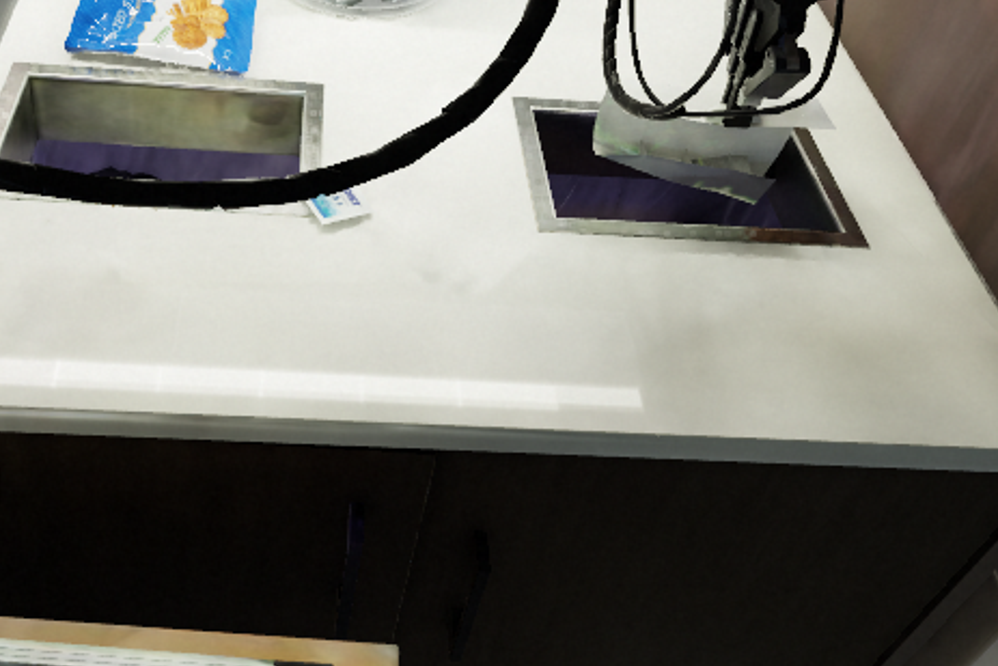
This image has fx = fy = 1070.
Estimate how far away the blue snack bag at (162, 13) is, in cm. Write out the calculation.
True size ≈ 16.7 cm
Edges: (79, 3), (254, 24)
Size in pixels = √((254 − 79)² + (24 − 3)²) = 176 px
Distance = focal length × true size ÷ size in pixels = 1070 × 16.7 ÷ 176 = 101.5 cm
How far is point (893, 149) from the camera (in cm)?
102.5
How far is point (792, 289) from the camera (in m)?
0.868
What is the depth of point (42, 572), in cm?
87.3
